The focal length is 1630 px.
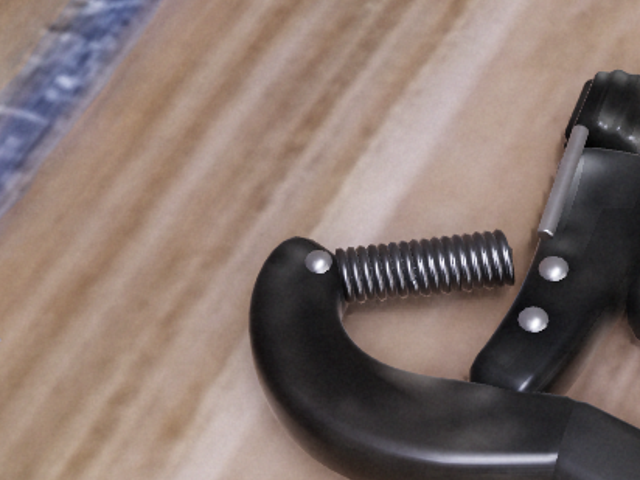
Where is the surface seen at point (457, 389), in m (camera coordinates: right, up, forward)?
(0.026, -0.028, 0.303)

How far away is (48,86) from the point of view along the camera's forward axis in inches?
14.84

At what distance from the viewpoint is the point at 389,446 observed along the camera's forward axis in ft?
0.976

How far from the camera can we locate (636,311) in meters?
0.316

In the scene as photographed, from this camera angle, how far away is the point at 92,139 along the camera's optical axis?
0.367 m

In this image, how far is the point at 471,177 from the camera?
35.4cm

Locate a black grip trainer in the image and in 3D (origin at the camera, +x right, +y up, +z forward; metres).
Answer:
(611,205), at (0.058, 0.007, 0.323)

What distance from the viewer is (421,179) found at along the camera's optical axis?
355 millimetres

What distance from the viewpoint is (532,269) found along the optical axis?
12.53 inches

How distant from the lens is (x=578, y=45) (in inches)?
14.67

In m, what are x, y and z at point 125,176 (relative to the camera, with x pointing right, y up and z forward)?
(-0.043, 0.014, 0.361)

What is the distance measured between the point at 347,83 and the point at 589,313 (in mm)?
90
